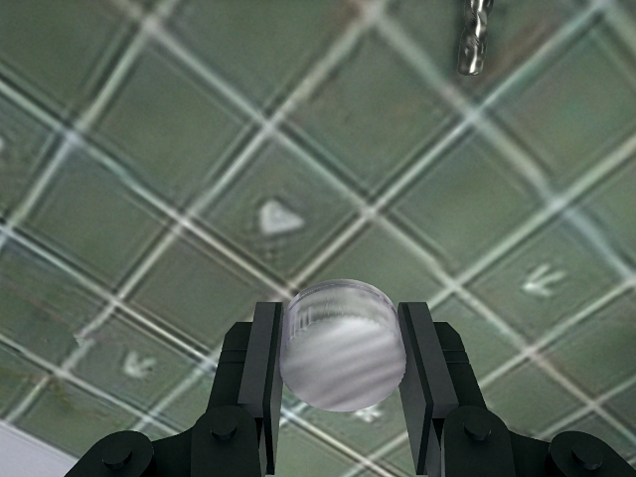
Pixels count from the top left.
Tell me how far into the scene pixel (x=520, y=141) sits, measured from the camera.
~183 millimetres
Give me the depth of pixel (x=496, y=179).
~190 millimetres
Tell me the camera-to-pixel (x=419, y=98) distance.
~176 millimetres
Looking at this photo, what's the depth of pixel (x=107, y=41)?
~168 millimetres
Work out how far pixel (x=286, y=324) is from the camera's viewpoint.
~133 millimetres
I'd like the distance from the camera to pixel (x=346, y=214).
~198 millimetres
